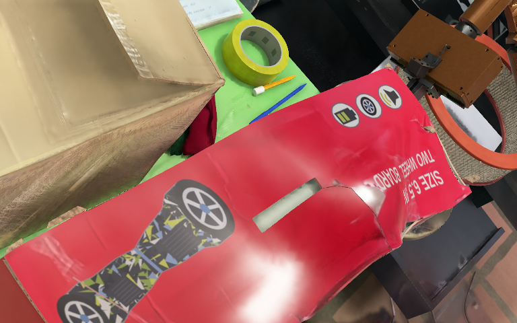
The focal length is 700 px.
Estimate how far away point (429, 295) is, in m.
1.89
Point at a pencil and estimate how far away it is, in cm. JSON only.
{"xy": [261, 88], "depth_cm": 119.2}
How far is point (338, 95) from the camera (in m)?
0.94
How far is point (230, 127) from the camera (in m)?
1.14
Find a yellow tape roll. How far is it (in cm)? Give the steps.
Location: (245, 30)
Edge pixels: (232, 30), (277, 75)
Apparent size = sqrt((277 - 232)**2 + (75 - 30)**2) = 64 px
Actual size ~ 10.6 cm
Distance = focal length * actual size / apparent size = 700 * 10.6 / 64 = 115.9 cm
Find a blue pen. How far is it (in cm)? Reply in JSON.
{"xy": [288, 96], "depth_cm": 122.1}
